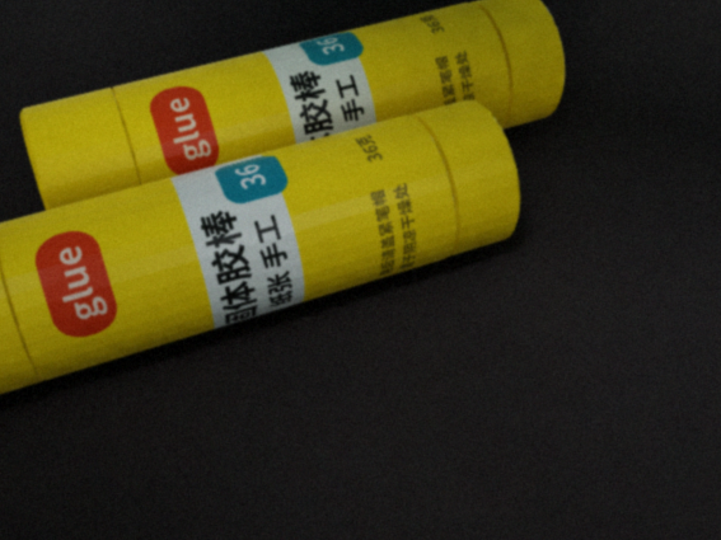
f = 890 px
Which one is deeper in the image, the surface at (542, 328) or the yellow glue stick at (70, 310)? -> the surface at (542, 328)
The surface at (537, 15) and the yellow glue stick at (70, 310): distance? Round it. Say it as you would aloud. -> twelve centimetres
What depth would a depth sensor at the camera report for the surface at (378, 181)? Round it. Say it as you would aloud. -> seventeen centimetres
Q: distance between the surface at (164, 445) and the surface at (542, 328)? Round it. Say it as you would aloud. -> eight centimetres
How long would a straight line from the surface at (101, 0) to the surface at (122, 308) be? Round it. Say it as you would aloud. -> thirteen centimetres
